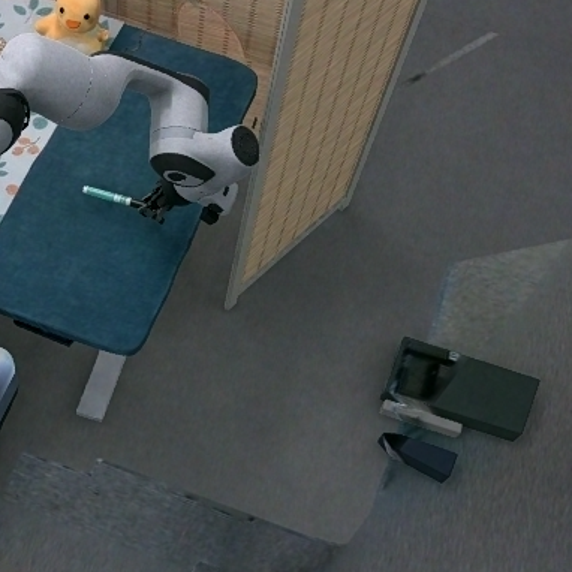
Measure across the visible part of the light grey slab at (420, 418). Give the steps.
Real size ≈ 21.3 cm
Edges: (382, 406), (461, 431)
Size in pixels = √((461 − 382)² + (431 − 406)²) = 83 px
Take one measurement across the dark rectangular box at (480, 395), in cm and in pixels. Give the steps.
Real size ≈ 37.6 cm
Edges: (390, 367), (530, 411)
Size in pixels = √((530 − 390)² + (411 − 367)²) = 147 px
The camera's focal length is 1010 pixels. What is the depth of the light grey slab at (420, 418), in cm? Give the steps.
Distance from the camera = focal length × real size / size in pixels = 1010 × 21.3 / 83 = 259.2 cm
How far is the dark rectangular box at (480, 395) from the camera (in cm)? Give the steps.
Distance from the camera = focal length × real size / size in pixels = 1010 × 37.6 / 147 = 258.3 cm
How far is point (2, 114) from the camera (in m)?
1.376
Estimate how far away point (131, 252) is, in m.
1.982
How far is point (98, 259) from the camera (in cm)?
197.2
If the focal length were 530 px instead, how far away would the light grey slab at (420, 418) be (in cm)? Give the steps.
Distance from the camera = focal length × real size / size in pixels = 530 × 21.3 / 83 = 136.0 cm
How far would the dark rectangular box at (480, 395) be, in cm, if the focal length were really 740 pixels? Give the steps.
Distance from the camera = focal length × real size / size in pixels = 740 × 37.6 / 147 = 189.3 cm
